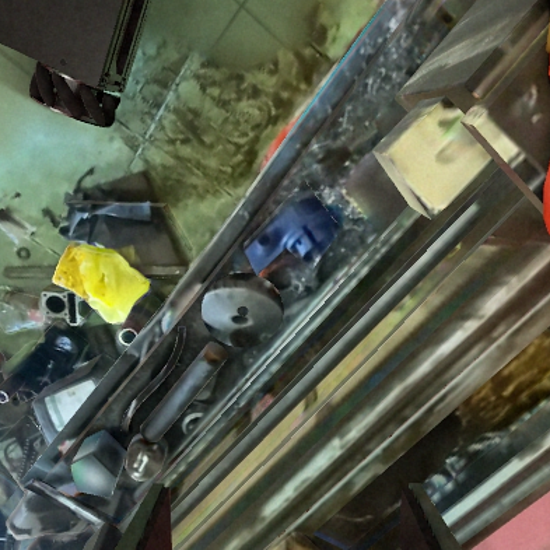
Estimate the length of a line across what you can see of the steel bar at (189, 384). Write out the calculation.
True size ≈ 16.3 cm
Edge pixels: (144, 439), (222, 345)
Size in pixels = sqrt((222 - 144)^2 + (439 - 345)^2) = 122 px
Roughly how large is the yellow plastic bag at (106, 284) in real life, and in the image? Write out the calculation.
True size ≈ 19.7 cm
Edge pixels: (64, 253), (134, 304)
Size in pixels = sqrt((134 - 64)^2 + (304 - 253)^2) = 87 px
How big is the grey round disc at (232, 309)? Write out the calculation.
True size ≈ 10.1 cm
Edge pixels: (201, 309), (284, 309)
Size in pixels = 284 - 201 = 83 px
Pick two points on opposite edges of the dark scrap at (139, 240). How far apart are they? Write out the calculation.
True size ≈ 29.2 cm
Edge pixels: (61, 237), (190, 242)
Size in pixels = sqrt((190 - 61)^2 + (242 - 237)^2) = 129 px
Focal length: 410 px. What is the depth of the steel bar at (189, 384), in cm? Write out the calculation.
Depth = focal length * true size / size in pixels = 410 * 16.3 / 122 = 54.8 cm
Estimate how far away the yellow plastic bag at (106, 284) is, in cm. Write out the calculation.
Depth = focal length * true size / size in pixels = 410 * 19.7 / 87 = 92.8 cm
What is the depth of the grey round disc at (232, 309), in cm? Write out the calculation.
Depth = focal length * true size / size in pixels = 410 * 10.1 / 83 = 49.9 cm
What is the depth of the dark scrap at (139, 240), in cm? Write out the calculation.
Depth = focal length * true size / size in pixels = 410 * 29.2 / 129 = 92.8 cm
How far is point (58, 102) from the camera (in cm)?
82.2
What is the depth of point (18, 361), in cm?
103.8
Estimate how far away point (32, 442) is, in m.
1.182
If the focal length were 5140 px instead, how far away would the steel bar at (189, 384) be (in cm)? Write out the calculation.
Depth = focal length * true size / size in pixels = 5140 * 16.3 / 122 = 686.7 cm
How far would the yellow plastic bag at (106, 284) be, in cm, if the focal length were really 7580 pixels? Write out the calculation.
Depth = focal length * true size / size in pixels = 7580 * 19.7 / 87 = 1716.4 cm
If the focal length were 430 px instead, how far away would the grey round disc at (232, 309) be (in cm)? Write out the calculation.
Depth = focal length * true size / size in pixels = 430 * 10.1 / 83 = 52.3 cm
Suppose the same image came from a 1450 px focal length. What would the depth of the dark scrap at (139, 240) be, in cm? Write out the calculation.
Depth = focal length * true size / size in pixels = 1450 * 29.2 / 129 = 328.2 cm
